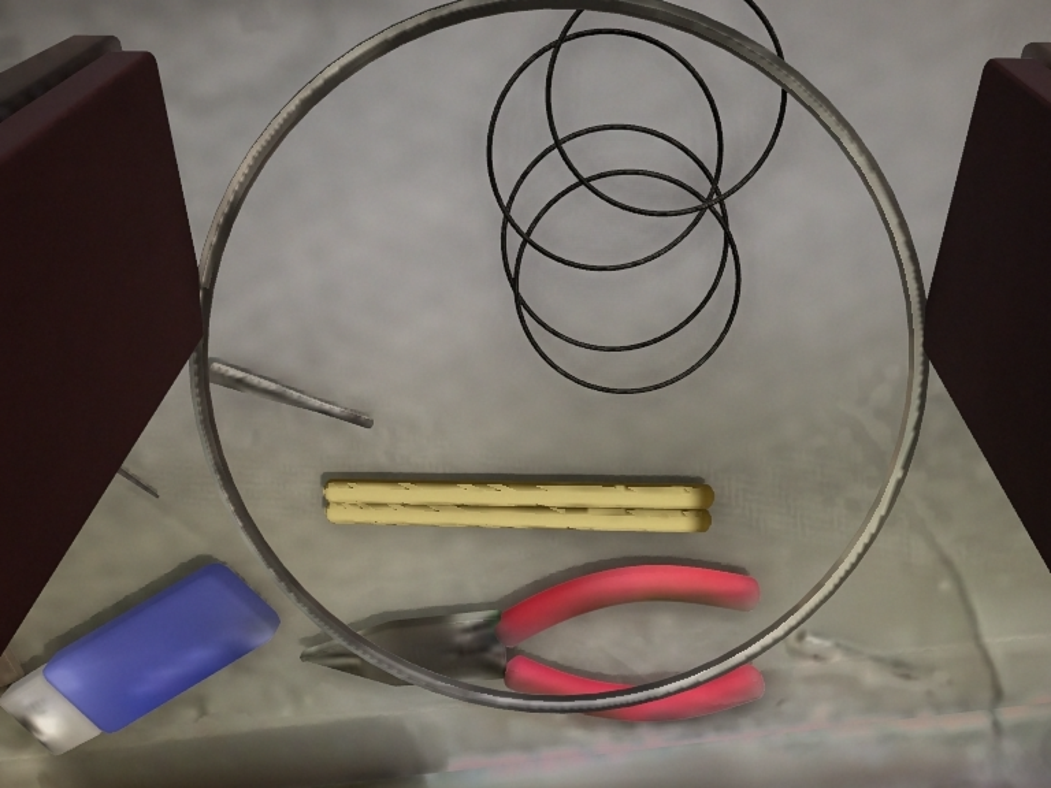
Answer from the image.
> Does the yellow sticks seen at (387, 501) measure less than 1.2 inches from side to side?
yes
> what length is the yellow sticks seen at (387, 501)
Use inches. Round it. Just the number.
4
